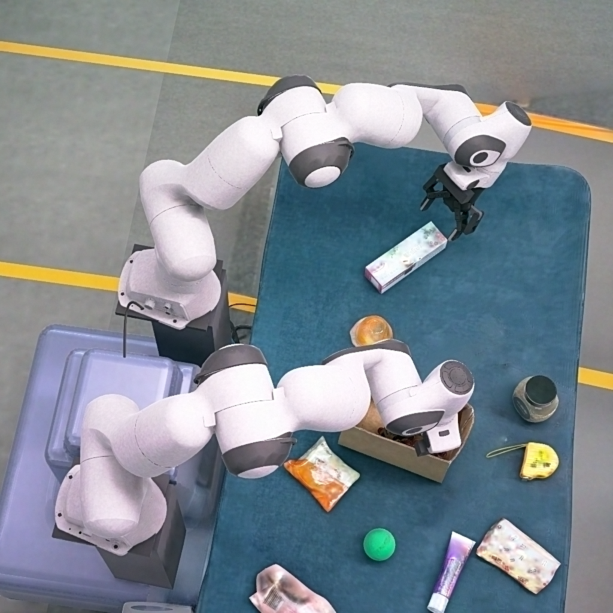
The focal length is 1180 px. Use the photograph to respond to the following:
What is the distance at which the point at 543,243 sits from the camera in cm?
268.6

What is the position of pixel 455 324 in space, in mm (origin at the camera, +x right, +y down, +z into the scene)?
(327, 39, 2600)

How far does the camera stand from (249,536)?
240.0 cm

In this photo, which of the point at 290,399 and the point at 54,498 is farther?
the point at 54,498

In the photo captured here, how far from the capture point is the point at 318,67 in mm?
3754

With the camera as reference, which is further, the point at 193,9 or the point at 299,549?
the point at 193,9

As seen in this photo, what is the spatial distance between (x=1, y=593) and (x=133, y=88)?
1.621 meters

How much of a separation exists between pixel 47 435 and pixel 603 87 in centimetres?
205.4

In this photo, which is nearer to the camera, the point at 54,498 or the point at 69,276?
the point at 54,498

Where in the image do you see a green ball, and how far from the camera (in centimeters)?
[378, 539], 234.2 centimeters

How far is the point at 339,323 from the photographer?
259.2 cm

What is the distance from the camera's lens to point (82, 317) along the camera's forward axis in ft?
11.120

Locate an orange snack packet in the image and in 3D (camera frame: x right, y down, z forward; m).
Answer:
[320, 478], at (0.029, 0.352, 2.427)

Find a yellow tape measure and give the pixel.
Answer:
(533,466)

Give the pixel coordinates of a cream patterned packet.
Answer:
(531,573)

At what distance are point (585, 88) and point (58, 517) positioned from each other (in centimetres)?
224.0

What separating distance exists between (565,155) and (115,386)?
178.9 cm

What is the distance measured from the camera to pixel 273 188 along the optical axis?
3.576 meters

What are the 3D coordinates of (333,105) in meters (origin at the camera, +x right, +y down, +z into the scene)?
(0.049, -0.361, 2.126)

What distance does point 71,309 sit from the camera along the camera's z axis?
11.148ft

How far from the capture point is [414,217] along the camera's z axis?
2703mm
